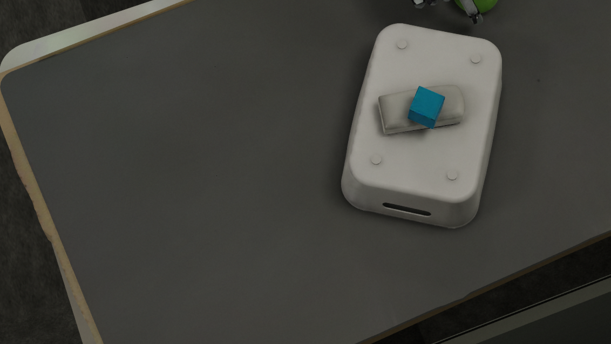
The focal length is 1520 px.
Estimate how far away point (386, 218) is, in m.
2.190
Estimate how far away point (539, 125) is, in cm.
224.0
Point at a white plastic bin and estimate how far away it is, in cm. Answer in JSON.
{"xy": [446, 176], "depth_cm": 211.5}
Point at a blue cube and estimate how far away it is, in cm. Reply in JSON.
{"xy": [420, 107], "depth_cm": 208.3}
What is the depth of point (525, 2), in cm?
232.5
